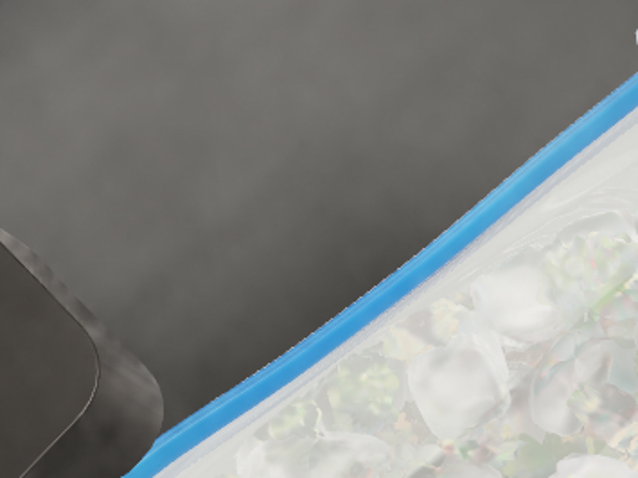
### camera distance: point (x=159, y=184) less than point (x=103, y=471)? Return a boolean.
false

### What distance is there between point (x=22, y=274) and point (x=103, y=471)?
3.5 cm

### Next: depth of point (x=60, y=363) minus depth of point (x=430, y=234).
-33.1 cm

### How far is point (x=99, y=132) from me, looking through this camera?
88.2 cm

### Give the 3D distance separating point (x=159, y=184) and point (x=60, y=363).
34.1 cm

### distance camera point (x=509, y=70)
88.4 cm

